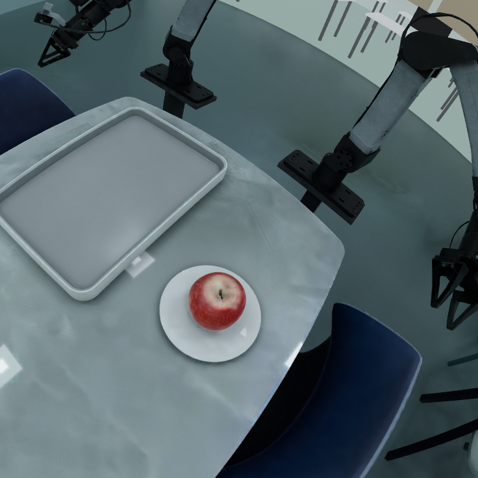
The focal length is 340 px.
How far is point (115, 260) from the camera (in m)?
0.52
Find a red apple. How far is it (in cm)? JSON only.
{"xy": [227, 301], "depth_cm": 45.1}
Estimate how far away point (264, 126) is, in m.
1.99
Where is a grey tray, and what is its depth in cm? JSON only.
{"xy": [73, 197], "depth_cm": 56.0}
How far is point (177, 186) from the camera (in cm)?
61.5
